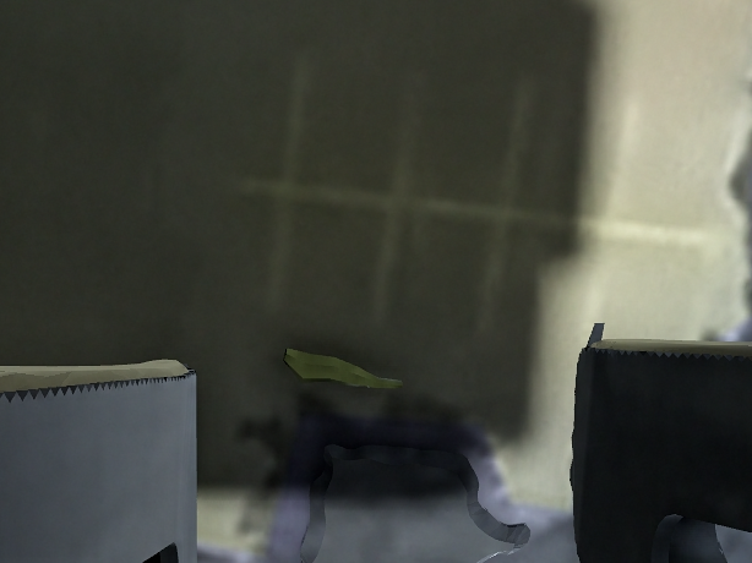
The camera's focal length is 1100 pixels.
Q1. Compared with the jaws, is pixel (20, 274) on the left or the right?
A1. left

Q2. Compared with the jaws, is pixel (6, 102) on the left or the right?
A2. left

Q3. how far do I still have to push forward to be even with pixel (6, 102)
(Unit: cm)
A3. 2.0 cm

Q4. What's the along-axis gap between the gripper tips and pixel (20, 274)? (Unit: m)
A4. 0.020 m

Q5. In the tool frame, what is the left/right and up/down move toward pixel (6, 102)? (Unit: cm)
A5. left: 3.3 cm and up: 2.3 cm

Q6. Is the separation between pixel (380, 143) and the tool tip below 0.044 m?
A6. yes

